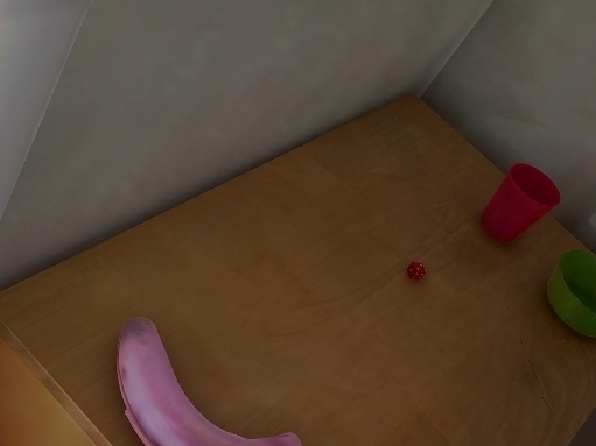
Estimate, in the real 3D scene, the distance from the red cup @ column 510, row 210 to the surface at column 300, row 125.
~0.30 meters
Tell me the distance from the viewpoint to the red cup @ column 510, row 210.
~1.27 meters
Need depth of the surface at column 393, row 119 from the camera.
~1.39 meters
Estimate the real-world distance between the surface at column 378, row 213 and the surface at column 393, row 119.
~0.22 meters
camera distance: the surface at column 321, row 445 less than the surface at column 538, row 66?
yes
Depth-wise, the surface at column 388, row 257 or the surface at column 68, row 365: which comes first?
the surface at column 68, row 365
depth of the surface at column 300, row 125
~1.18 meters
